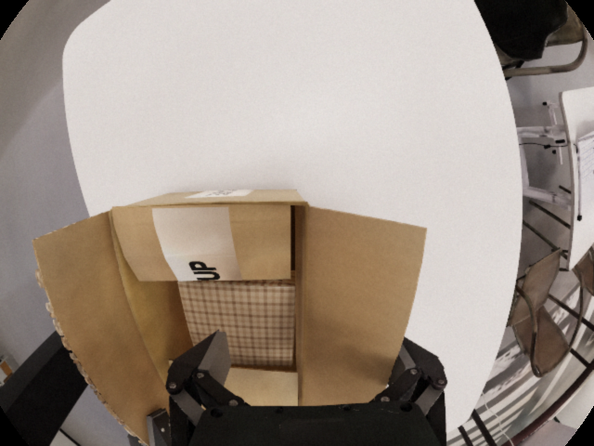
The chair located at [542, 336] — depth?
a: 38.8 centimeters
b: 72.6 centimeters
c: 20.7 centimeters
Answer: b
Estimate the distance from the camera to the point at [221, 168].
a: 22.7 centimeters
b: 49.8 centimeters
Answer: a
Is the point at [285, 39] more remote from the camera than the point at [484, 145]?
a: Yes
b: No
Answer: b
